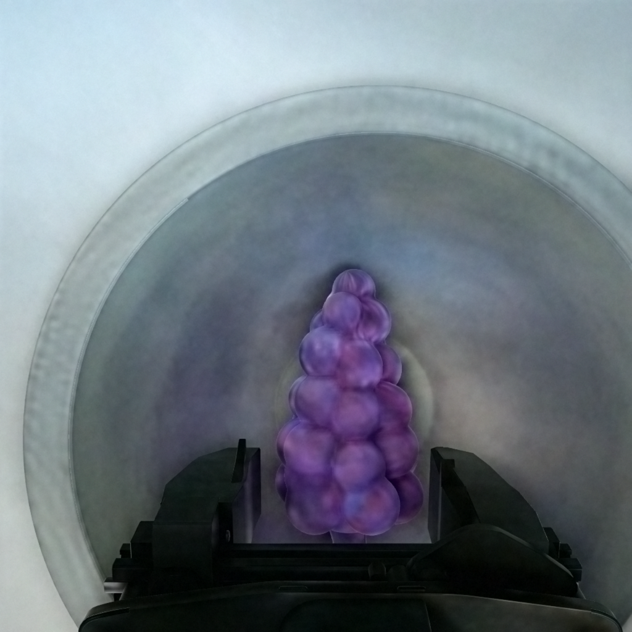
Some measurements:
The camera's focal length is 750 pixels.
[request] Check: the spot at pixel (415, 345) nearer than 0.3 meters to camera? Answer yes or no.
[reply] yes
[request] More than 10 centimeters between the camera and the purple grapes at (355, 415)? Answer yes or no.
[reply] yes
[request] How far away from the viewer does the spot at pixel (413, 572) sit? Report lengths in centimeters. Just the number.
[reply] 14.6
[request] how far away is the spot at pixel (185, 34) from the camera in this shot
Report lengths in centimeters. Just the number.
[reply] 17.1
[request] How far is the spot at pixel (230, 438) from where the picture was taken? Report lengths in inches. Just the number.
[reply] 8.8
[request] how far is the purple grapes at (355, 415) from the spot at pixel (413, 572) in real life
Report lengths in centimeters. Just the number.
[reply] 5.5
